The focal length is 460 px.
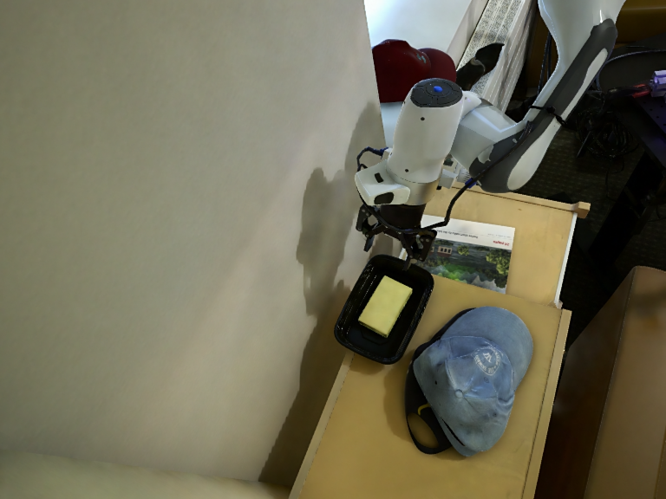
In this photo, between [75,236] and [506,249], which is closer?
[75,236]

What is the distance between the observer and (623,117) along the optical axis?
1.10 metres

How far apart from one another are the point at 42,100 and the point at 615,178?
2020mm

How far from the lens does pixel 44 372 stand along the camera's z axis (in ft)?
1.42

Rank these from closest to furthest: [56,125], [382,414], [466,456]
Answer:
[56,125], [466,456], [382,414]

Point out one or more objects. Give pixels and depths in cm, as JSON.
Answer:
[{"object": "yellow sponge", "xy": [378, 307], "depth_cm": 96.9}, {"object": "light blue cap", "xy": [473, 398], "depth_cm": 76.7}, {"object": "dark twisted strip", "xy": [469, 76], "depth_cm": 135.5}]

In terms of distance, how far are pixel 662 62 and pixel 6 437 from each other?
1.48 metres

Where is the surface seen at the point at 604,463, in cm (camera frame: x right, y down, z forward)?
(48.0, 37.7, 81.9)

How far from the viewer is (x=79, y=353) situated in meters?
0.46

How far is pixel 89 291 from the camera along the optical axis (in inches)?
17.84

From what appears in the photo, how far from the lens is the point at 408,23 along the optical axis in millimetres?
1356

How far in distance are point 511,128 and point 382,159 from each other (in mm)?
245

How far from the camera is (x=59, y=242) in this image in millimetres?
408

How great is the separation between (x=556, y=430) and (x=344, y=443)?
691 millimetres

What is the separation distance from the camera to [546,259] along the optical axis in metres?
1.01

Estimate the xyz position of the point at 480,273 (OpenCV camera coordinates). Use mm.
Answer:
(327, 53, 1026)

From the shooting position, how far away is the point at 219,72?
1.726 feet

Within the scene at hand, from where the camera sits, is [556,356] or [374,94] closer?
[556,356]
